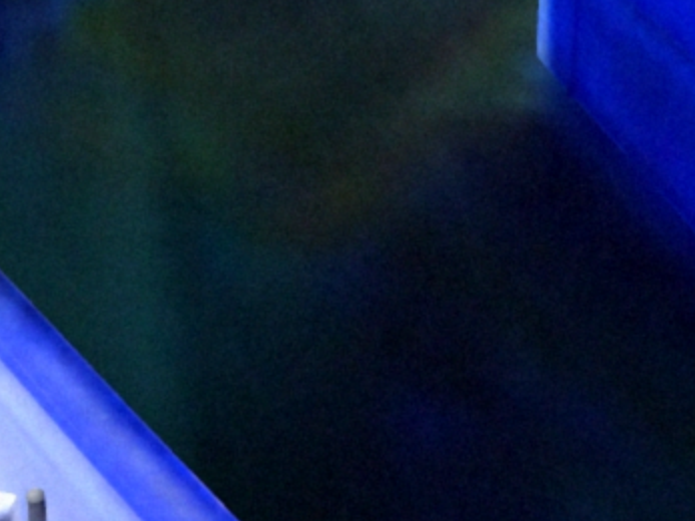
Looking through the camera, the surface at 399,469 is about 55.6 cm away.
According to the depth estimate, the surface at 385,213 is 70.6 cm from the camera.
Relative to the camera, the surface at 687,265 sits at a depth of 68.1 cm.
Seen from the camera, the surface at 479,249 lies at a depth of 68.4 cm.
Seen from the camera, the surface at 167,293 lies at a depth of 64.5 cm.
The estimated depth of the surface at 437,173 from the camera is 74.0 cm.
